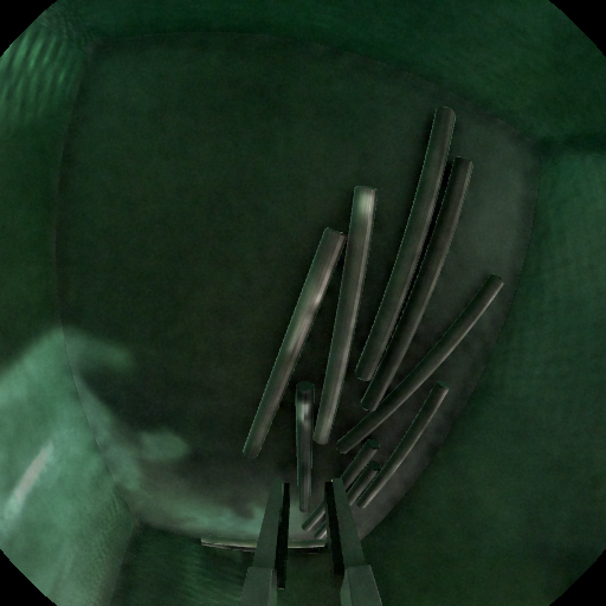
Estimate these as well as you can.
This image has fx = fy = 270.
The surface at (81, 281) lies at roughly 6.9 cm from the camera.
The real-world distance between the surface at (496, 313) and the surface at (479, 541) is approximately 9.9 cm.
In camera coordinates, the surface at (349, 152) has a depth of 6.5 cm.
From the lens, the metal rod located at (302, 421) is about 8.6 cm away.
